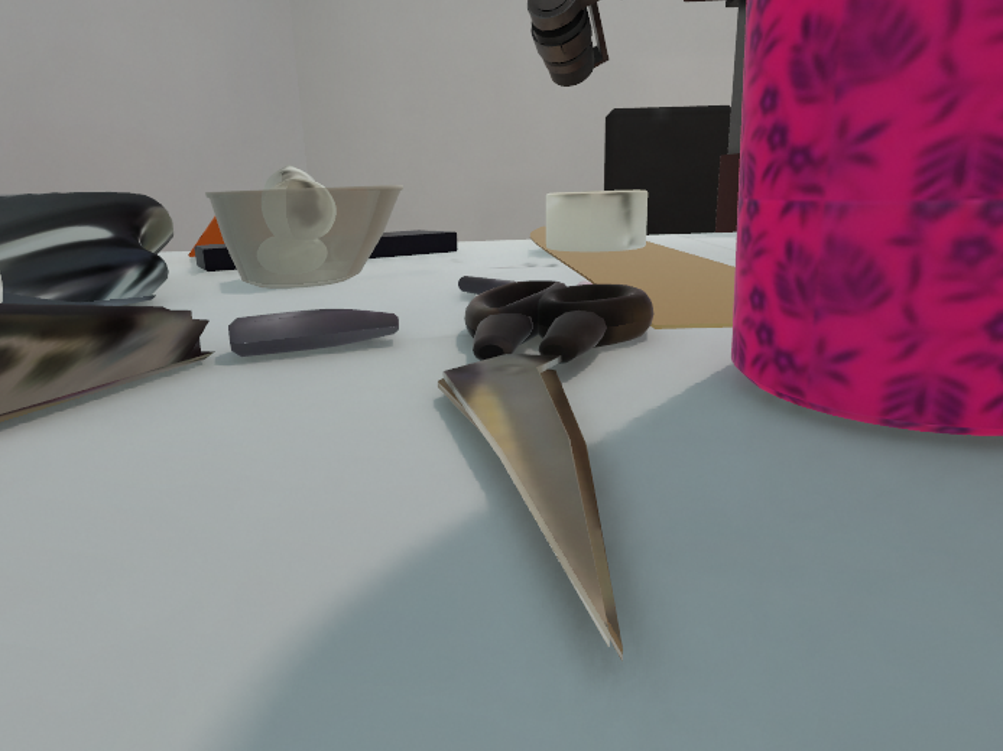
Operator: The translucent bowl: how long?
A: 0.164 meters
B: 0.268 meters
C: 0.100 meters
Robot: C
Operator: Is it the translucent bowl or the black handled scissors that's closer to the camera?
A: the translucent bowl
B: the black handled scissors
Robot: B
